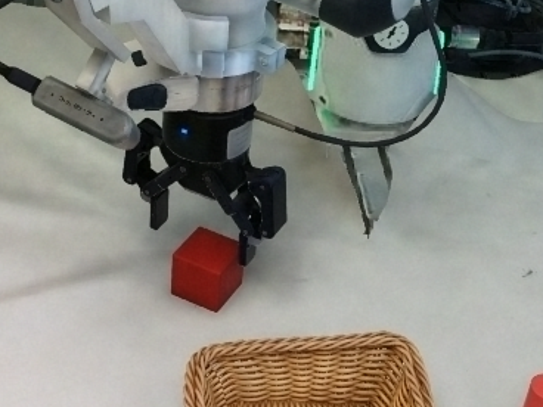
### Of the surface at (x=521, y=6) and the red cube at (x=213, y=264), which has the smaller depth? Answer in a sentence.
Checking the surface at (x=521, y=6) against the red cube at (x=213, y=264), the one with less depth is the red cube at (x=213, y=264).

### What's the camera depth reading for the surface at (x=338, y=266)? Answer in a sentence.
The distance between the lens and the surface at (x=338, y=266) is 1.138m.

### Find the depth of the surface at (x=6, y=344). Tell me briefly.
The camera depth at the surface at (x=6, y=344) is 1.019m.

